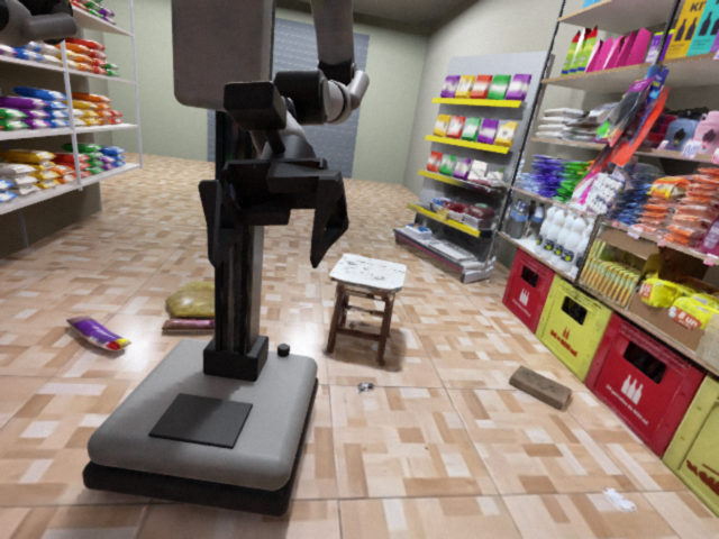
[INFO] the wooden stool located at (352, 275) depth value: 1.54 metres.
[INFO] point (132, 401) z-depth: 0.98 metres.
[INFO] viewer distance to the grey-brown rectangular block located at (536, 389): 1.55 metres.
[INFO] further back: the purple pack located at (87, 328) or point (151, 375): The purple pack located at (87, 328).
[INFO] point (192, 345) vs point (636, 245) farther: Point (636, 245).
